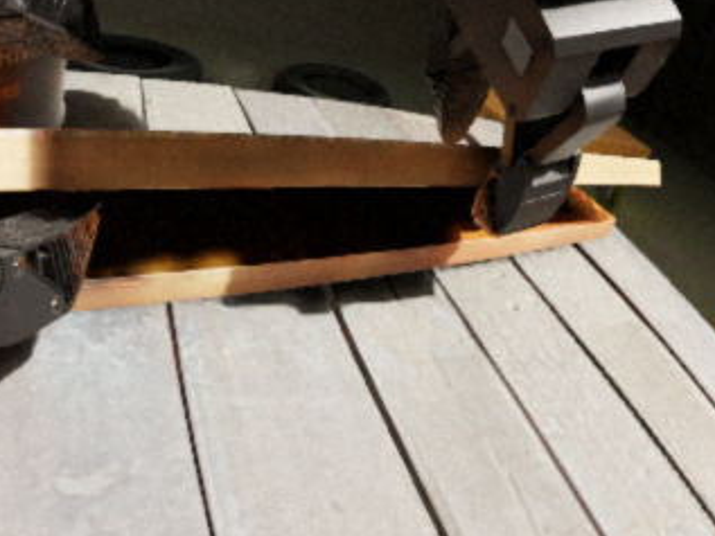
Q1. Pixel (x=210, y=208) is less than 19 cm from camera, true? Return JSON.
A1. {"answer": false}

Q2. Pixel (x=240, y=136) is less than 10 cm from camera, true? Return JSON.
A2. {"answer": false}

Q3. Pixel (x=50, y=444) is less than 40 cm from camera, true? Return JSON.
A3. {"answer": true}

